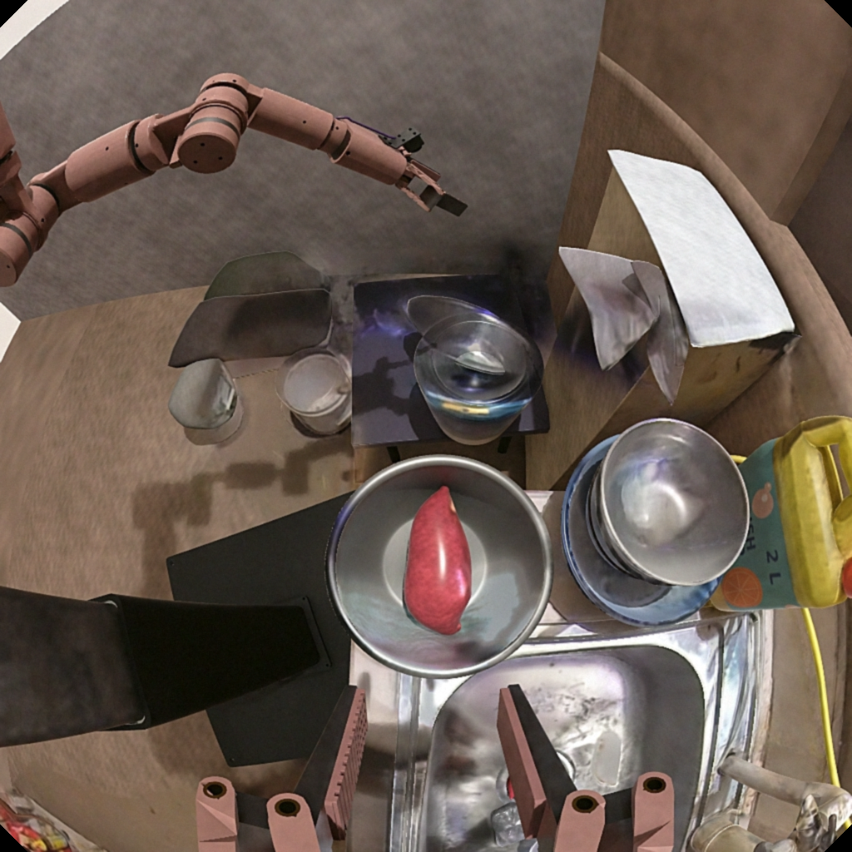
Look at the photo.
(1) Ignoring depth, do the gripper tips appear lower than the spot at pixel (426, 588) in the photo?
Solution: Yes
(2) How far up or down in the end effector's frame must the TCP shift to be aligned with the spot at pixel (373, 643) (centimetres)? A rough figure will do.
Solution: Down: 2 centimeters
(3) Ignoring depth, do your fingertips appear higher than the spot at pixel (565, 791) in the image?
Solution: Yes
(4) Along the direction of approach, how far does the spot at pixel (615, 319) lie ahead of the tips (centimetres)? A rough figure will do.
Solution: Roughly 29 centimeters
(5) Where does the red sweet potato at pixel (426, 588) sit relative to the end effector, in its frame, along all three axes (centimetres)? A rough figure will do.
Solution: Left: 0 centimeters, up: 1 centimeter, forward: 11 centimeters
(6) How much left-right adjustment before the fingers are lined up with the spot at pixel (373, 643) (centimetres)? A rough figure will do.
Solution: Left: 3 centimeters
